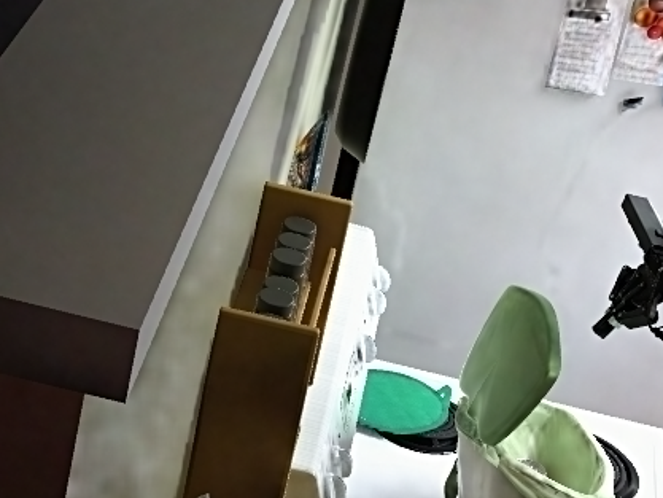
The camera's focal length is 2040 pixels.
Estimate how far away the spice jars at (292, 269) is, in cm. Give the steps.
Real span ≈ 4.6 cm
Edges: (268, 262), (308, 274)
Span in pixels = √((308 − 268)² + (274 − 262)²) = 42 px
Distance from the camera = focal length × real span / span in pixels = 2040 × 4.6 / 42 = 223.4 cm
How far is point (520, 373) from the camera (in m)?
2.874
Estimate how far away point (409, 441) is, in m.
3.391
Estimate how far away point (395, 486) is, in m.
3.216
